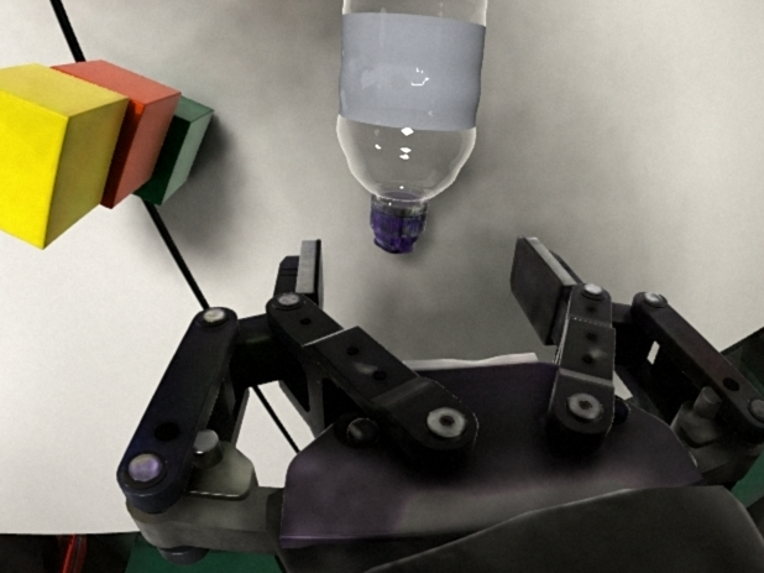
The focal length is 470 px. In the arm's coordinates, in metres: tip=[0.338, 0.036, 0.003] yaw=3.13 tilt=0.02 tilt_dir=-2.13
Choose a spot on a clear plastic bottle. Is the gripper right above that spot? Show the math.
Clear plastic bottle: pixel (439, 42)
Going straight down, the gripper lands at: (394, 195)
Offset right in the image: about 0.017 m
Offset up in the image: about 0.076 m
Image right, in the arm's axes = (cos(yaw), sin(yaw)) = (cos(3.13), sin(3.13)) = (-1.000, 0.012)
Image up, in the arm's axes = (-sin(yaw), cos(yaw)) = (-0.012, -1.000)
Move = offset right * image right + offset up * image up = 0.017 * (-1.000, 0.012) + 0.076 * (-0.012, -1.000) = (-0.018, -0.076) m
New position = tip + move = (0.338, 0.036) + (-0.018, -0.076) = (0.320, -0.040) m
Distance to move = sqrt((-0.018)^2 + (-0.076)^2) = 0.078 m
Lined up (within 0.02 m)? 0.078 >= 0.02, so no
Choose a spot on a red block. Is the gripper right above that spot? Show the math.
Red block: pixel (147, 139)
Going straight down, the gripper lands at: (394, 195)
Offset right in the image: about -0.113 m
Offset up in the image: about 0.038 m
Image right, in the arm's axes = (cos(yaw), sin(yaw)) = (cos(3.13), sin(3.13)) = (-1.000, 0.012)
Image up, in the arm's axes = (-sin(yaw), cos(yaw)) = (-0.012, -1.000)
Move = offset right * image right + offset up * image up = -0.113 * (-1.000, 0.012) + 0.038 * (-0.012, -1.000) = (0.113, -0.039) m
New position = tip + move = (0.338, 0.036) + (0.113, -0.039) = (0.451, -0.003) m
Distance to move = sqrt(0.113^2 + (-0.039)^2) = 0.120 m
Lined up (within 0.02 m)? 0.120 >= 0.02, so no
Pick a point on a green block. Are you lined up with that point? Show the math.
Green block: pixel (189, 119)
Going straight down, the gripper lands at: (394, 195)
Offset right in the image: about -0.102 m
Offset up in the image: about 0.041 m
Image right, in the arm's axes = (cos(yaw), sin(yaw)) = (cos(3.13), sin(3.13)) = (-1.000, 0.012)
Image up, in the arm's axes = (-sin(yaw), cos(yaw)) = (-0.012, -1.000)
Move = offset right * image right + offset up * image up = -0.102 * (-1.000, 0.012) + 0.041 * (-0.012, -1.000) = (0.102, -0.042) m
New position = tip + move = (0.338, 0.036) + (0.102, -0.042) = (0.440, -0.006) m
Distance to move = sqrt(0.102^2 + (-0.042)^2) = 0.110 m
Lined up (within 0.02 m)? 0.110 >= 0.02, so no
